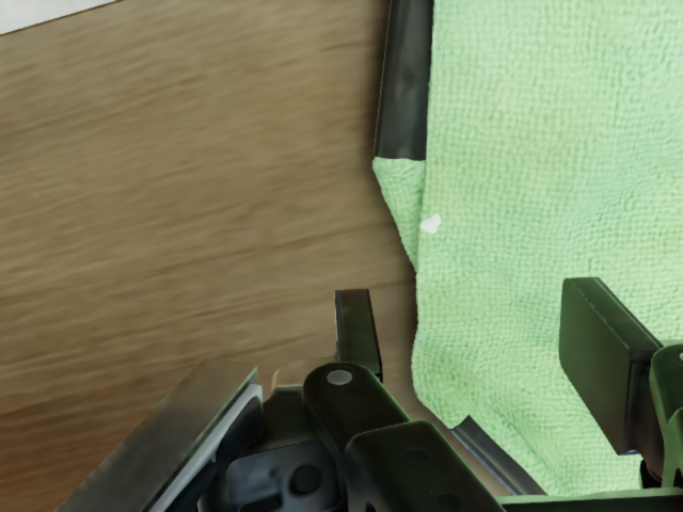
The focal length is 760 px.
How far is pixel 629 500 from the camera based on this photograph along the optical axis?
95 mm

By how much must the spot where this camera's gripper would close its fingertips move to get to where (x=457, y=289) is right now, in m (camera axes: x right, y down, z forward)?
(0.007, -0.004, 0.053)

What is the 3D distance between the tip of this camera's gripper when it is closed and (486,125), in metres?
0.059

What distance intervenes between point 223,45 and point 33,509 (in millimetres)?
165

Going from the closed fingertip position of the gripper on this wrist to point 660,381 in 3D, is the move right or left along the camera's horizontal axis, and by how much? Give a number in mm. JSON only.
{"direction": "right", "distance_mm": 22}

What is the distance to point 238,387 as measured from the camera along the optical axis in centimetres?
11.2

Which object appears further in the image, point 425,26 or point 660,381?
point 425,26

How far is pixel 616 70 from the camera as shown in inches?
7.66

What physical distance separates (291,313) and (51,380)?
7.9 centimetres

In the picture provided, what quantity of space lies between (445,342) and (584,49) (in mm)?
91

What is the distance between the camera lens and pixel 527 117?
0.653ft

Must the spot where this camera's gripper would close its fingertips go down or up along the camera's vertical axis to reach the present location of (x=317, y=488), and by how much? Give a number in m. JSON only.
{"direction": "down", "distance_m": 0.022}

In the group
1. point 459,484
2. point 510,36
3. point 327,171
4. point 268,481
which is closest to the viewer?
point 459,484

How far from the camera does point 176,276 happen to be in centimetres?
22.7

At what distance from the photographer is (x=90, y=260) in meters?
0.225

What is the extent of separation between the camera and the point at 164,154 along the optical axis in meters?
0.215

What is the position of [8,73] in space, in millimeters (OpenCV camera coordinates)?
(-91, -50, 206)

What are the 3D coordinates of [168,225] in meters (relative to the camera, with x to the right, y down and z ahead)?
(-0.051, -0.009, 0.222)

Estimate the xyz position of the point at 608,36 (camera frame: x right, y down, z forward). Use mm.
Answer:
(67, -55, 191)

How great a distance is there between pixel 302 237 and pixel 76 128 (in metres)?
0.071

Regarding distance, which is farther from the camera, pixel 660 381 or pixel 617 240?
pixel 617 240

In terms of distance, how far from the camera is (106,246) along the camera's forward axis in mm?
224

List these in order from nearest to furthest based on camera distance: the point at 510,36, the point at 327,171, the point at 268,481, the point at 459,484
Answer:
1. the point at 459,484
2. the point at 268,481
3. the point at 510,36
4. the point at 327,171

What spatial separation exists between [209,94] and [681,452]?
155 millimetres

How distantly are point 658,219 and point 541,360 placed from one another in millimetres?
55

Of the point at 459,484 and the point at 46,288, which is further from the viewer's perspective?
the point at 46,288

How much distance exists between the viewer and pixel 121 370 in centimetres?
23.7
